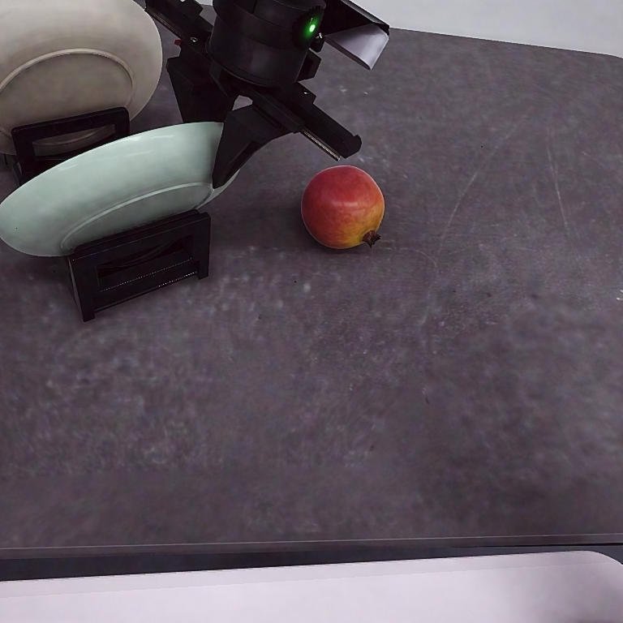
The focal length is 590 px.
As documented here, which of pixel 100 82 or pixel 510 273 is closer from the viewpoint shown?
pixel 100 82

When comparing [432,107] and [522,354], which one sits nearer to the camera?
[522,354]

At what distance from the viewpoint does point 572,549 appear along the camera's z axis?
3.983 feet

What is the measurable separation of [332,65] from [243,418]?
529 millimetres

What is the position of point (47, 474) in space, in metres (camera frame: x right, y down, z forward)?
(-0.185, 0.115, 0.413)

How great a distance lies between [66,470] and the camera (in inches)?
16.42

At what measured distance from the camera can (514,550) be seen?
119.5 centimetres

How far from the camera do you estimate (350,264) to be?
1.888 feet

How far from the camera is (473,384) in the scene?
51.2cm

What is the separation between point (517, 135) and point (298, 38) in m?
0.505

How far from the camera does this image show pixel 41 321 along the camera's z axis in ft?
1.594

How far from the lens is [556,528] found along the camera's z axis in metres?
0.446

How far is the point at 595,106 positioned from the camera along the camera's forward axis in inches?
32.31

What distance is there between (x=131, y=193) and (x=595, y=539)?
16.91 inches

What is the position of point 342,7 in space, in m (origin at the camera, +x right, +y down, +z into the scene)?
(0.019, -0.190, 0.368)

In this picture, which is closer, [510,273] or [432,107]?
[510,273]

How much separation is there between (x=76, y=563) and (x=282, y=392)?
80.6 cm

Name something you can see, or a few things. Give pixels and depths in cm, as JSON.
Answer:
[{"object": "pomegranate", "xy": [339, 212], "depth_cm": 52.8}, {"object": "black dish rack", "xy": [122, 273], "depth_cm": 48.6}]
